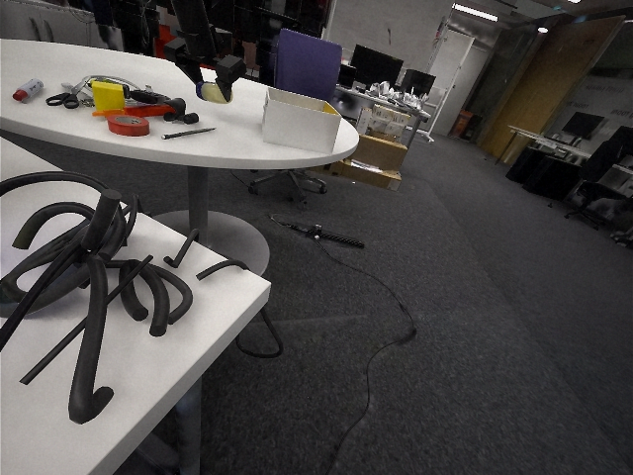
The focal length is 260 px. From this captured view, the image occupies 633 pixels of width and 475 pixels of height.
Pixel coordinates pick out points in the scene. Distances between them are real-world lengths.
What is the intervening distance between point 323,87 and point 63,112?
1851 millimetres

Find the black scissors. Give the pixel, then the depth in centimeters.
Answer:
(66, 96), 53.8 centimeters

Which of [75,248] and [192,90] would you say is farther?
[192,90]

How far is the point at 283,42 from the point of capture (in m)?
1.87

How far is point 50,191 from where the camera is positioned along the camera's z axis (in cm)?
26.5

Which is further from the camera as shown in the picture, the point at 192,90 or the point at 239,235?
the point at 239,235

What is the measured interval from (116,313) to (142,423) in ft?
0.25

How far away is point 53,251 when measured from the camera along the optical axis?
0.20 m

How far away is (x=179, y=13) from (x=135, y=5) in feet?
6.73

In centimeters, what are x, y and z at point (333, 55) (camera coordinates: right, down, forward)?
(12.7, -132.8, 193.1)

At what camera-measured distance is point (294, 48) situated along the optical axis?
6.219 ft

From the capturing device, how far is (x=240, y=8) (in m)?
1.99

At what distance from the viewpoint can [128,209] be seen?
0.662ft

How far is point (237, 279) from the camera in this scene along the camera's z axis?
23.0 cm

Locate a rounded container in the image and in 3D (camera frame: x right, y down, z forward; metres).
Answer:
(203,89), at (-0.269, -0.352, 0.628)

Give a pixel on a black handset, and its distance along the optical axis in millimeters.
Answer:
(136,96), 538 millimeters

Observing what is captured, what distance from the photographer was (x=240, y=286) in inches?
8.83

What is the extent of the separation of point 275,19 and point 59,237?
2.50m

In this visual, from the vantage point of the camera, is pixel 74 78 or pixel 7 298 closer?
pixel 7 298

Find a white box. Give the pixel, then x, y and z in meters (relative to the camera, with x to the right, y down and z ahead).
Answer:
(289, 124), at (-0.065, -0.270, 0.629)

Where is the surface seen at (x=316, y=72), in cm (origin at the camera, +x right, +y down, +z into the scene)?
(-0.4, -123.1, 197.4)
